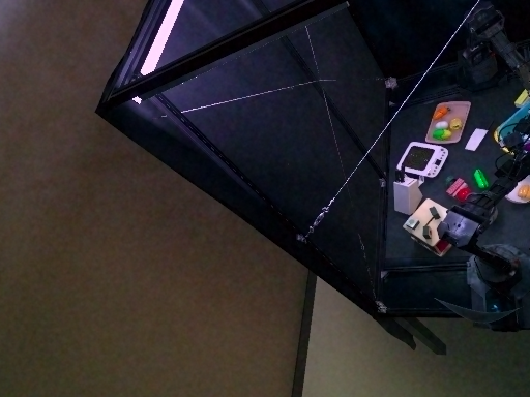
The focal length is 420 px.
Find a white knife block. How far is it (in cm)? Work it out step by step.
Pixel: (407, 196)
Edge pixels: (407, 176), (409, 214)
Span in pixels = sqrt((409 - 407)^2 + (214 - 176)^2) = 38 px
Real span ≈ 15.7 cm
Distance = focal length * real span / span in pixels = 420 * 15.7 / 38 = 173.5 cm
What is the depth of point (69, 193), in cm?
147.6
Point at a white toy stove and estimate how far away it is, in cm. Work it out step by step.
Pixel: (430, 165)
Edge pixels: (403, 154), (443, 164)
Span in pixels = sqrt((443 - 403)^2 + (164 - 154)^2) = 41 px
Real span ≈ 18.1 cm
Distance = focal length * real span / span in pixels = 420 * 18.1 / 41 = 185.4 cm
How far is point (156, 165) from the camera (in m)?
1.817
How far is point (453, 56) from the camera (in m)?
2.041
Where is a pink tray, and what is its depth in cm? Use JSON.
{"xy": [457, 109], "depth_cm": 187.3}
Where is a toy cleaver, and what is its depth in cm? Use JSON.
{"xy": [473, 143], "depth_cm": 173.9}
